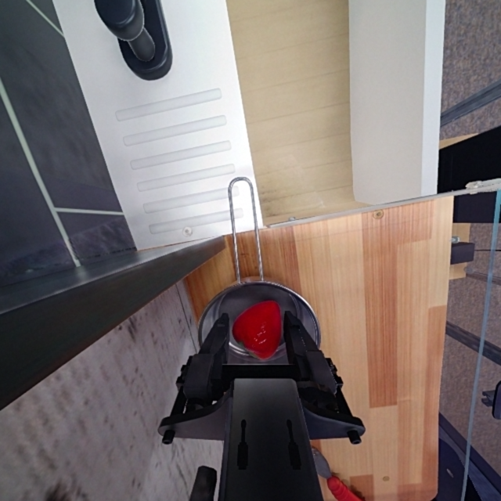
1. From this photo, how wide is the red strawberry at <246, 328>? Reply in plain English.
The real-world width of the red strawberry at <246, 328> is close to 4.0 centimeters.
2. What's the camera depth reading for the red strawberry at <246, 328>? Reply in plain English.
The range from the camera to the red strawberry at <246, 328> is 11.6 centimeters.
